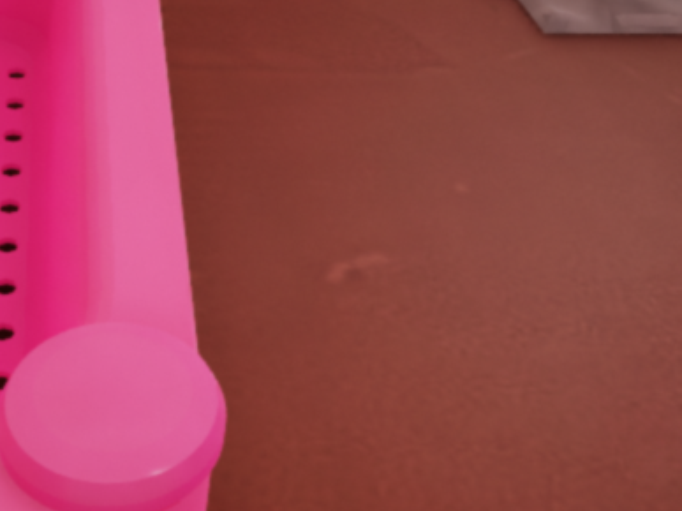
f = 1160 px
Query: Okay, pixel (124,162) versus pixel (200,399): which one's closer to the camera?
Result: Pixel (200,399).
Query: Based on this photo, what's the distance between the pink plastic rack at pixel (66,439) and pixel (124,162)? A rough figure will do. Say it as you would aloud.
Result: Seven centimetres.
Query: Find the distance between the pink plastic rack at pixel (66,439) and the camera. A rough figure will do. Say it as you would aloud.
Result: Fifteen centimetres.
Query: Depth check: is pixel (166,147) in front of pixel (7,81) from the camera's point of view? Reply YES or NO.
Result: YES.
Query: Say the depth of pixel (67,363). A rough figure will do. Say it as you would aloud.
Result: Fifteen centimetres.
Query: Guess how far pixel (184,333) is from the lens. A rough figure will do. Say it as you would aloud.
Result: Seventeen centimetres.
